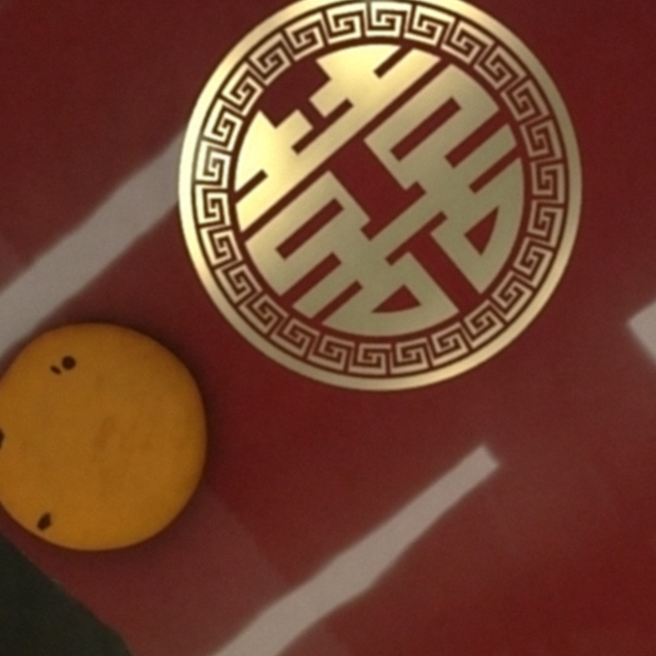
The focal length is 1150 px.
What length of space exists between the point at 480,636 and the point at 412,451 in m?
0.04

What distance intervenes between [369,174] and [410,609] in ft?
0.27

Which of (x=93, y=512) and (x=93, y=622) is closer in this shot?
(x=93, y=622)

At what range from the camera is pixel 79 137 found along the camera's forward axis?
206mm

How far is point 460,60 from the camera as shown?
19.9 cm

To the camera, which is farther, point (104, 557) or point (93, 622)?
point (104, 557)

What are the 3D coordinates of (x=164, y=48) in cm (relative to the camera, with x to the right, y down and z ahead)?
(-2.8, -4.9, 20.2)

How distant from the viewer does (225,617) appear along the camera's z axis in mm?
220

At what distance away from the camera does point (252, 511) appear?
21.6 centimetres

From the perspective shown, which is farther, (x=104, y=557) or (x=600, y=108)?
(x=104, y=557)

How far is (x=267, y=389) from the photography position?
21.1cm

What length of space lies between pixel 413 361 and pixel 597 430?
3.6 centimetres

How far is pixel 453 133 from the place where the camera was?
0.20 m

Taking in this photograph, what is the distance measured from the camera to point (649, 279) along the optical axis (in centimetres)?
20.3

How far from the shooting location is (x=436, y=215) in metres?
0.20

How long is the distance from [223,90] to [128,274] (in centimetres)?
3.7

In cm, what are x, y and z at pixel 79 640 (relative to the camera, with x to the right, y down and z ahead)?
(-1.7, 2.2, 8.0)
